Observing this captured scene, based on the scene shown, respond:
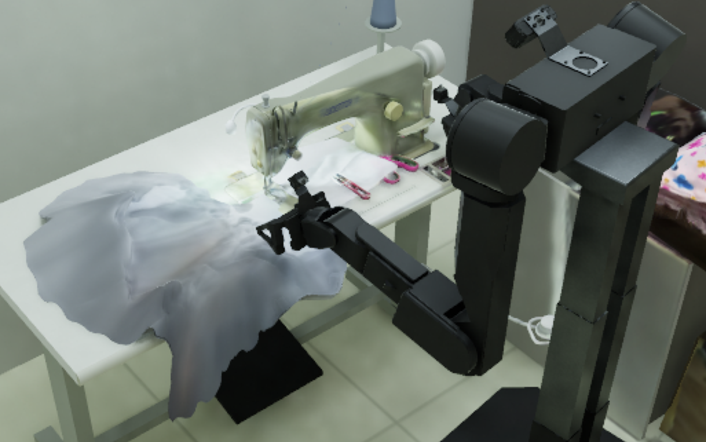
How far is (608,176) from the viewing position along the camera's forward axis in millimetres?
1765

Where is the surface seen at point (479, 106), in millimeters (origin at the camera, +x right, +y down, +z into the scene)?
(189, -170, 1704)

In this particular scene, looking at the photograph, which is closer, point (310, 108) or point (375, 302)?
point (310, 108)

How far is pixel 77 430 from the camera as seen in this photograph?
2.485 metres

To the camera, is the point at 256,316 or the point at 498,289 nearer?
the point at 498,289

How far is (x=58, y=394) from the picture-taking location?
2.468 metres

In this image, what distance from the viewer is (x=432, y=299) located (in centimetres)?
189.6

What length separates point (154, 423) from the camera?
110.55 inches

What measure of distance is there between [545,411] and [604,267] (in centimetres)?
39.5

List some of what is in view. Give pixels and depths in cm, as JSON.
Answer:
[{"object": "beige sewing machine", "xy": [303, 117], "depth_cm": 233.2}, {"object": "white sewing machine handwheel", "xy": [432, 57], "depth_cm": 251.1}]

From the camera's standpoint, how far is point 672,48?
6.281 feet

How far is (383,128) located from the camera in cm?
250.2

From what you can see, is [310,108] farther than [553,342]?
Yes

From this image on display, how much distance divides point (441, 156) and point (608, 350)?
669 millimetres

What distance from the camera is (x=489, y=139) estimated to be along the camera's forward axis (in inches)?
65.56

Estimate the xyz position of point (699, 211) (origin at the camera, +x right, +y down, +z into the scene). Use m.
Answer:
(0.760, -0.020, 2.512)

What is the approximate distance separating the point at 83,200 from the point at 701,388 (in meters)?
1.544

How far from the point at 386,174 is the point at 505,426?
66.0 cm
